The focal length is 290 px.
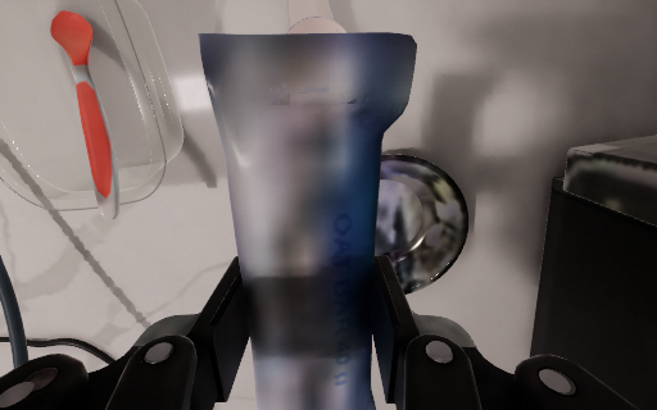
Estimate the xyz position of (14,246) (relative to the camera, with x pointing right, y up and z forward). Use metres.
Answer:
(-0.310, -0.041, 0.287)

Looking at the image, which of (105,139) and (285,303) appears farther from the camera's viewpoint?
(105,139)

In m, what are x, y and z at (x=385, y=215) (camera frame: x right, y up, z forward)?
(0.052, -0.010, 0.266)

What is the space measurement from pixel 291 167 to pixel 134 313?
34.2 cm

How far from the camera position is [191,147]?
0.812 feet

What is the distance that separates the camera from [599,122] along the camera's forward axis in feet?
0.769

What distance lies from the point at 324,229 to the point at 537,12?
0.806ft

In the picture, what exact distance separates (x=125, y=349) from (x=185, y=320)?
0.359 metres

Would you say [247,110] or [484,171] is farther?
[484,171]

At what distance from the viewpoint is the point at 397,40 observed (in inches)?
2.49

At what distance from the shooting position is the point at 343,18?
0.211 meters

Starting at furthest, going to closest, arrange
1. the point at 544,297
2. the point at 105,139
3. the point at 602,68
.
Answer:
the point at 544,297, the point at 602,68, the point at 105,139

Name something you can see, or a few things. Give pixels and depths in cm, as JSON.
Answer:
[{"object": "black power cord", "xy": [87, 349], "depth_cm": 32.8}]

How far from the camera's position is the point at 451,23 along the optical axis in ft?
0.692

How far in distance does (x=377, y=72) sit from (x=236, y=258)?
0.226ft

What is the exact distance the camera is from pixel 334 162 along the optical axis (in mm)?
72

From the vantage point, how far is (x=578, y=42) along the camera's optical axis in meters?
0.214

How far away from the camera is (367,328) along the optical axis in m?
0.095
